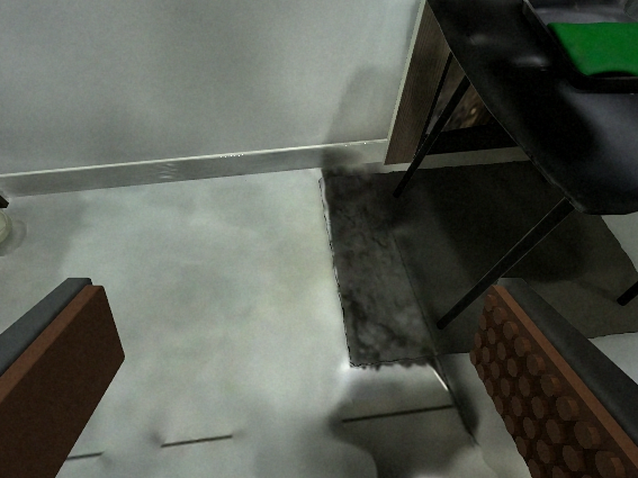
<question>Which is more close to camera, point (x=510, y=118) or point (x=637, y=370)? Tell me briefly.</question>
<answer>The nearer one is point (x=510, y=118).</answer>
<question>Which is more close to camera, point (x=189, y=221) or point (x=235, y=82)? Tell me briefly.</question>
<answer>The nearer one is point (x=235, y=82).</answer>
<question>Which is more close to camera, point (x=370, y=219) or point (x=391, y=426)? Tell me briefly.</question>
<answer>The nearer one is point (x=391, y=426).</answer>
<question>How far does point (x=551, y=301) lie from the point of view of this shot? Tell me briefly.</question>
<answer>Point (x=551, y=301) sits about 76.1 centimeters away.</answer>
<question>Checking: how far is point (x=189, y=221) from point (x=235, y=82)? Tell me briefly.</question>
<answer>~32.7 centimeters</answer>
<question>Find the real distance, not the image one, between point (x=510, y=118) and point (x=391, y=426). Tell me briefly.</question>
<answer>That's roughly 51.5 centimeters.</answer>
